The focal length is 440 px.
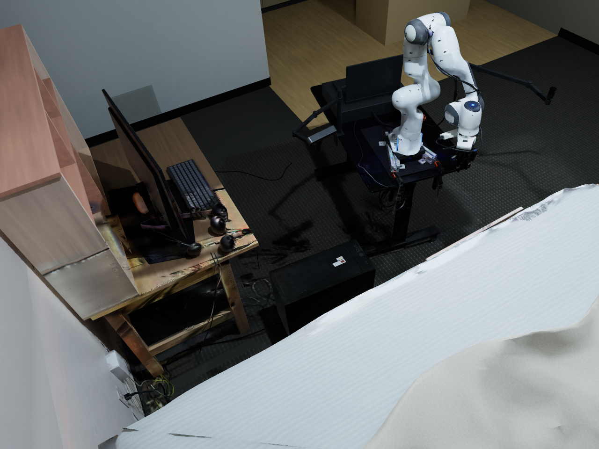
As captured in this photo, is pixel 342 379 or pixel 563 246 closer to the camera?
pixel 342 379

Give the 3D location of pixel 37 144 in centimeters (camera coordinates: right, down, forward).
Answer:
(-89.2, -27.3, 148.4)

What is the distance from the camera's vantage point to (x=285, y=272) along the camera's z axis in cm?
237.1

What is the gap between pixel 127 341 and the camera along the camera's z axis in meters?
2.16

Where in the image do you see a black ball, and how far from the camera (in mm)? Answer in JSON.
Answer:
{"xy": [218, 214], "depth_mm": 2160}

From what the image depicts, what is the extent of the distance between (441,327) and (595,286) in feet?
1.71

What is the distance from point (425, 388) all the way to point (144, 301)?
1.39 metres

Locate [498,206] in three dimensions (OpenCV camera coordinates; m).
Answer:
(1.456, -0.132, 3.190)

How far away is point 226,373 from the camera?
129.3 cm

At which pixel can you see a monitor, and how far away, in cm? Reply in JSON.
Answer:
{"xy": [157, 182], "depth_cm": 178.1}

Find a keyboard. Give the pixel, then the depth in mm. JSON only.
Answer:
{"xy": [198, 192], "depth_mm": 2344}

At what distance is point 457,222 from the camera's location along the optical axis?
311.3cm

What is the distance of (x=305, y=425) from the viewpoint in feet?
3.79

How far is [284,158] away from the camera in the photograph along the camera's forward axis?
368.9 cm

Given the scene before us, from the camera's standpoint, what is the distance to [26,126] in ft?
5.11

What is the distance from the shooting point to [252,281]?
2898 millimetres

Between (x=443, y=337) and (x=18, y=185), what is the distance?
1.37 m

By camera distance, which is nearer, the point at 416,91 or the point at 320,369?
the point at 320,369

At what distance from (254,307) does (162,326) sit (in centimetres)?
58.2
